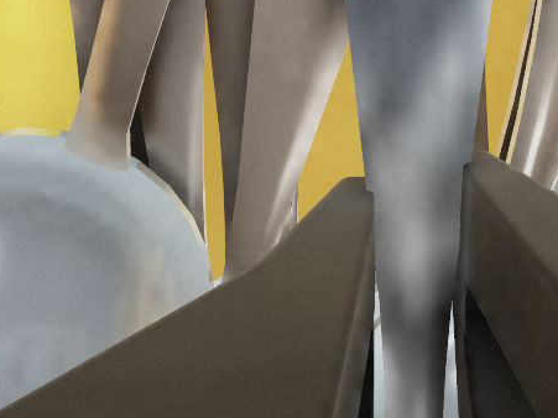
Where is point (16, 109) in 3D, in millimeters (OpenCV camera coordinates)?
(-37, -14, 172)

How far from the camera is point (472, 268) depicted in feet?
0.317

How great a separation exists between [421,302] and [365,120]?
2.0 cm

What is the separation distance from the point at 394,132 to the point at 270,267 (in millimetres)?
25

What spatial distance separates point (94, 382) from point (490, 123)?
0.118m

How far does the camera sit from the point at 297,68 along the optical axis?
0.429 ft

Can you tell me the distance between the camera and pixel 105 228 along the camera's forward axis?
0.167 m

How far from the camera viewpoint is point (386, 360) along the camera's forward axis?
4.65 inches

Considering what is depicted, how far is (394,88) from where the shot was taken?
0.323 ft

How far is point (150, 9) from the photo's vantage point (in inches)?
4.76

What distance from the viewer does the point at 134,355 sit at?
6.3cm

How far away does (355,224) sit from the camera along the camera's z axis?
0.092 metres

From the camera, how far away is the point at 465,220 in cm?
10.1

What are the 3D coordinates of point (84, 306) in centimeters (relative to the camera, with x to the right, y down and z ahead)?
(-2.8, 1.4, 17.7)

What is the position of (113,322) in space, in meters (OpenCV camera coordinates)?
(-0.024, 0.016, 0.176)
